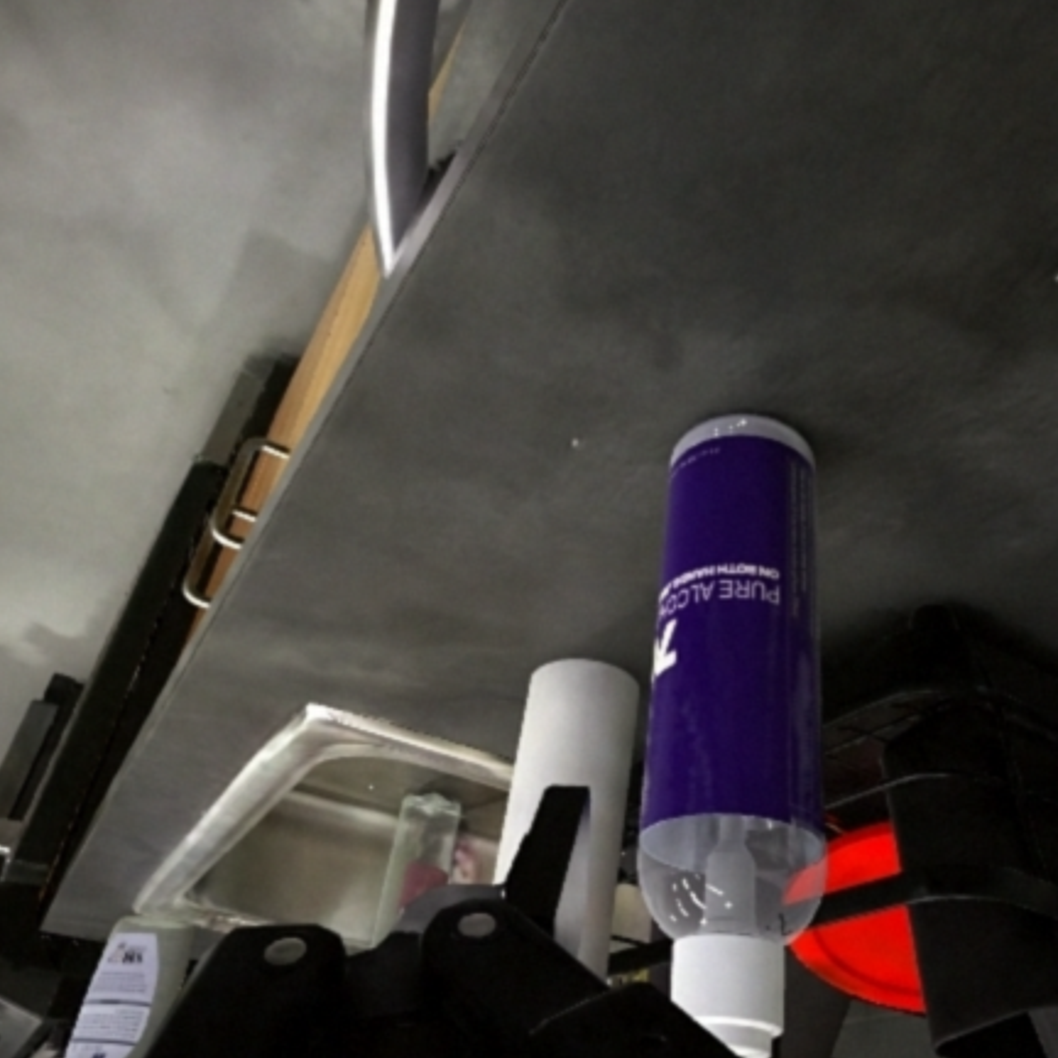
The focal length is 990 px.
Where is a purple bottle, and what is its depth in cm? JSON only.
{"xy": [753, 877], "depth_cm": 22.7}
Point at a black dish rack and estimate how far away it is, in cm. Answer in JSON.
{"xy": [865, 904], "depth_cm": 31.2}
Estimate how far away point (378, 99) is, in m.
0.321
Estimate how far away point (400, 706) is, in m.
0.506
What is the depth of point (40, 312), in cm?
148.2
